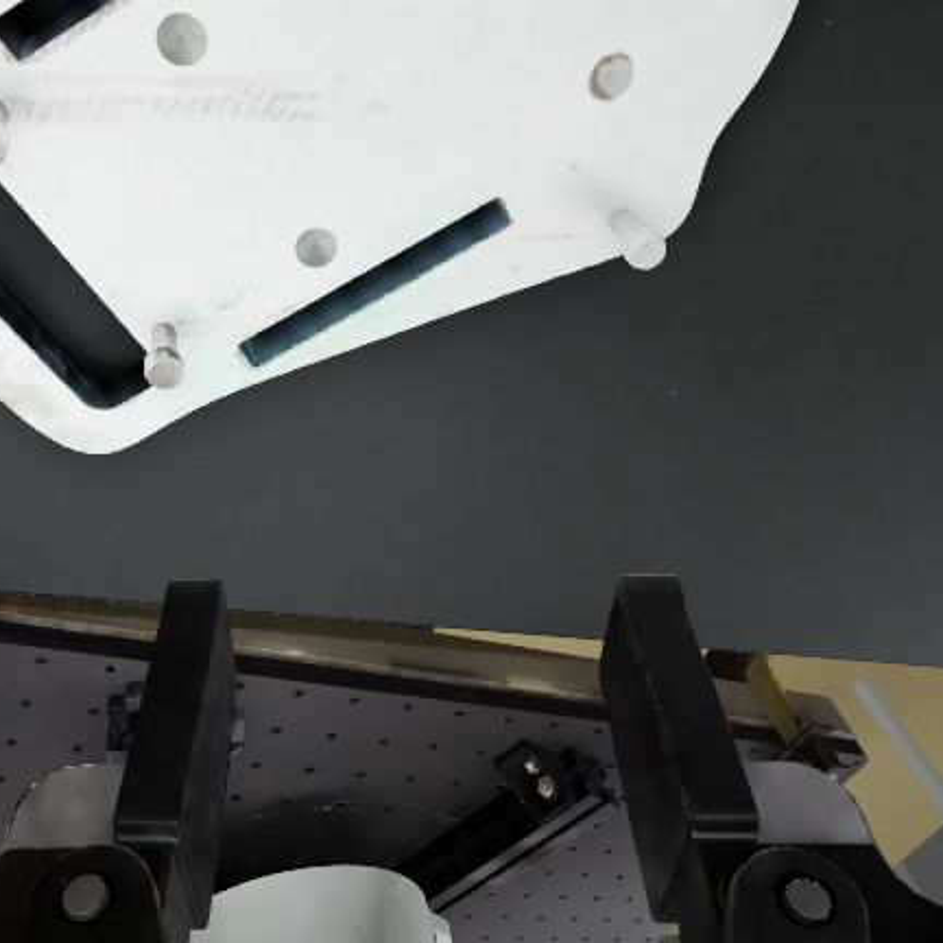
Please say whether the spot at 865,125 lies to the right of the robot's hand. Yes
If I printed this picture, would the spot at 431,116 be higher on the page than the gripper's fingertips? Yes
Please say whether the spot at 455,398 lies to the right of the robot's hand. Yes
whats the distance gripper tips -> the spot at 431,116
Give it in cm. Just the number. 18.2
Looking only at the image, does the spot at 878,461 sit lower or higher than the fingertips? Higher
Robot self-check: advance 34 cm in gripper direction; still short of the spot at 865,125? No
